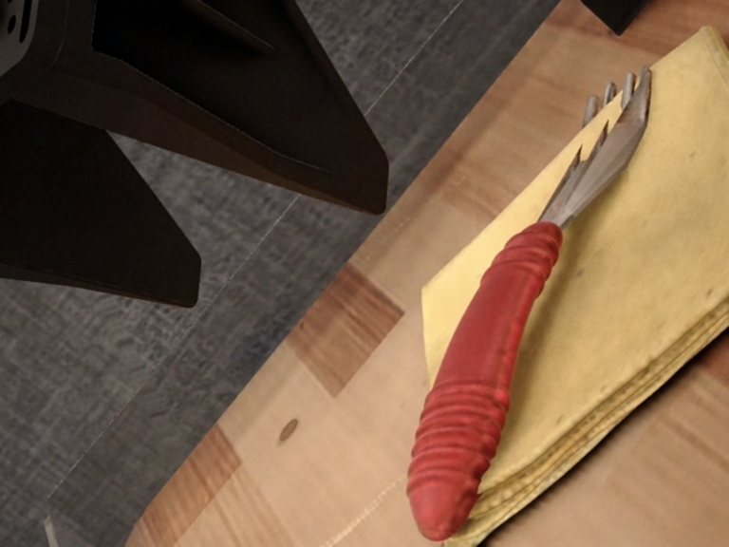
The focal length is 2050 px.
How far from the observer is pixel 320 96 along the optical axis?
15.38 inches

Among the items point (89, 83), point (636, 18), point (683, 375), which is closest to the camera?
point (89, 83)

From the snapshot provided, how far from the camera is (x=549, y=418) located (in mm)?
426

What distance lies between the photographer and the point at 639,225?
0.458m

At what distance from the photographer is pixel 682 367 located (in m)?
0.411

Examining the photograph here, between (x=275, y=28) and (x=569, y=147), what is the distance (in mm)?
138

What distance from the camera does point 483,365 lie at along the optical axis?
1.444 feet

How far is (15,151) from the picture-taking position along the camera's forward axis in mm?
444

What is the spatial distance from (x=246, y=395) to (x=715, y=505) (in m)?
0.255

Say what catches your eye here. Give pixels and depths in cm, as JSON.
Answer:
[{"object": "fork", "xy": [439, 439], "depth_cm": 43.4}]

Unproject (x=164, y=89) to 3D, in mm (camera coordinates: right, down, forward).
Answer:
(-34, -32, 354)

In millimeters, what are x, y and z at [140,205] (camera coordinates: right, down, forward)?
(-50, -15, 456)

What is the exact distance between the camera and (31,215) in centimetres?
44.2

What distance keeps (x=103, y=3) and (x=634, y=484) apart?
136mm

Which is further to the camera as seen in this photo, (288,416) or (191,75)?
(288,416)

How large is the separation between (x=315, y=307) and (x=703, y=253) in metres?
0.201

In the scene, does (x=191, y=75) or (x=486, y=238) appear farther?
(x=486, y=238)

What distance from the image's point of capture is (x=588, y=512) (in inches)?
15.89
